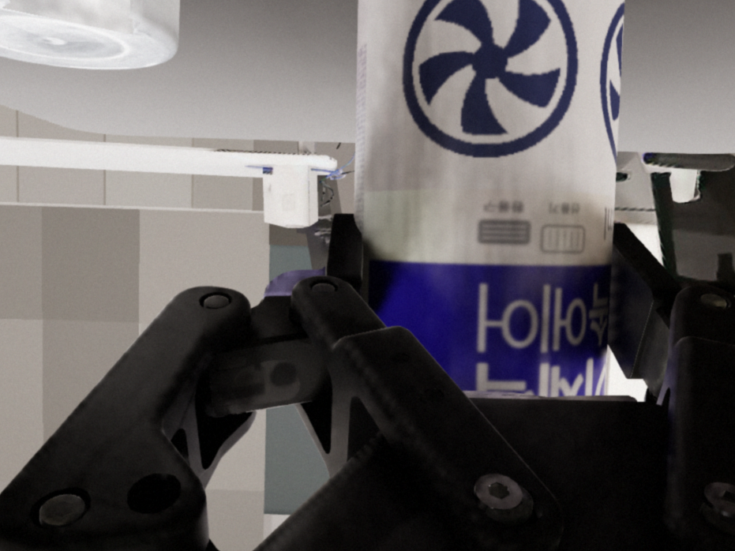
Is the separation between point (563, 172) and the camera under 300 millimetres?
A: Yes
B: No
A
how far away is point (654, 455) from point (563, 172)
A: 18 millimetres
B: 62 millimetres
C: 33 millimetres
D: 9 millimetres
B
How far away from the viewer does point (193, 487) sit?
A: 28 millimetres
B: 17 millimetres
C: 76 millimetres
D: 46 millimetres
C
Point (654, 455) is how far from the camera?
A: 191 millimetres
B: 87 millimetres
B
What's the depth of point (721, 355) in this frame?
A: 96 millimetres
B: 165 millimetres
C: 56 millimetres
A
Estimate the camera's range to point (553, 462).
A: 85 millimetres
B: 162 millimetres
A
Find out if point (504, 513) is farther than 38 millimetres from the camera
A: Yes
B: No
A
